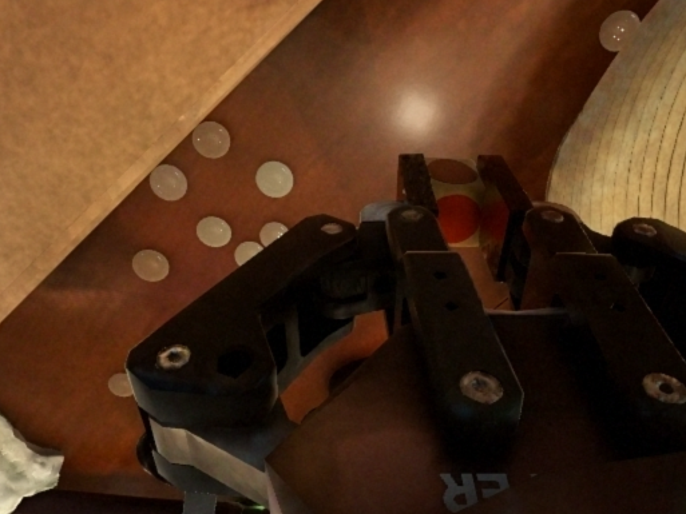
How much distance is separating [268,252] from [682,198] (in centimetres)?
18.0

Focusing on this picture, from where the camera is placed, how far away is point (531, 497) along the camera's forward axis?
4.7 cm

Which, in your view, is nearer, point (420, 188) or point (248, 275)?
point (248, 275)

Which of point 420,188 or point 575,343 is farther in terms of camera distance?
point 420,188

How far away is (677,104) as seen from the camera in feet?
0.676

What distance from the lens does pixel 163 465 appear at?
9.6cm

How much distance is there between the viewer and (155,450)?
9.5cm

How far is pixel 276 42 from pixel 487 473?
0.785 ft

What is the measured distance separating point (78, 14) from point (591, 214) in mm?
247

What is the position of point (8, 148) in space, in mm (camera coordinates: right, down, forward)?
(-177, -57, 298)

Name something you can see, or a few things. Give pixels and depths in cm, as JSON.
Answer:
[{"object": "glass pebble", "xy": [147, 259], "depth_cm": 32.8}]

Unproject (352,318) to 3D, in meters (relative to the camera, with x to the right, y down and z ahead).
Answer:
(0.002, 0.014, 0.131)

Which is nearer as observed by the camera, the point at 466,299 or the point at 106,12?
the point at 466,299

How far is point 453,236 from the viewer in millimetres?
162

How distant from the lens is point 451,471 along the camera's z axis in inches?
2.83

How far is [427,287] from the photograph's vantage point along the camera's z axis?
96mm

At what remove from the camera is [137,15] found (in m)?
0.261

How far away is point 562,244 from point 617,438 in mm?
48
